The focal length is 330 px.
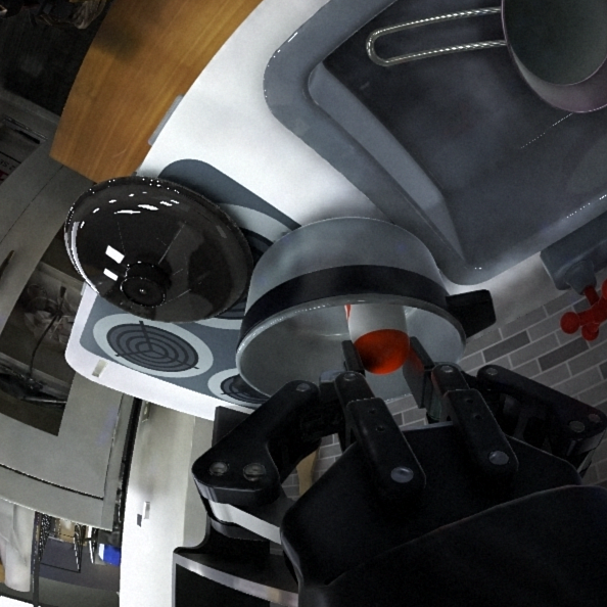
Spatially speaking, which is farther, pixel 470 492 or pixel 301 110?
pixel 301 110

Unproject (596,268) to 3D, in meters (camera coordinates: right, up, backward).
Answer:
(0.199, 0.025, -0.160)

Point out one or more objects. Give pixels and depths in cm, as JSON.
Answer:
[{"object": "pan", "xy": [558, 59], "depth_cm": 12.6}, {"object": "black pot lid", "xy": [190, 243], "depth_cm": 15.9}, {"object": "red tap", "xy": [603, 305], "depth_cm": 13.4}]

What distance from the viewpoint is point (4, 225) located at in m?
0.551

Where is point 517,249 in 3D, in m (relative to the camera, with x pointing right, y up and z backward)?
(0.136, 0.035, -0.177)

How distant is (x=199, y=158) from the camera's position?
137 millimetres

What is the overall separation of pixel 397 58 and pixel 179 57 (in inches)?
22.41

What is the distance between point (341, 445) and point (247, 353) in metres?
0.087

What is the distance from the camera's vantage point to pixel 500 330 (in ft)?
0.835

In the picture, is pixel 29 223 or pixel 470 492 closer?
pixel 470 492

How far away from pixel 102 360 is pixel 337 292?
0.307 metres

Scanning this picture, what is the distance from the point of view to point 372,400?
0.099 metres

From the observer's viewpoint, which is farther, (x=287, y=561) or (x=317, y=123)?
(x=317, y=123)

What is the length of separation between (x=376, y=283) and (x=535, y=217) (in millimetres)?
137

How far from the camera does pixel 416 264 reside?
0.146m

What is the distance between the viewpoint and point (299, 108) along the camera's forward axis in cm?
11.7

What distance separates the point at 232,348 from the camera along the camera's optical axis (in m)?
0.277

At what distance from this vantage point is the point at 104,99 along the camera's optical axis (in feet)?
1.703
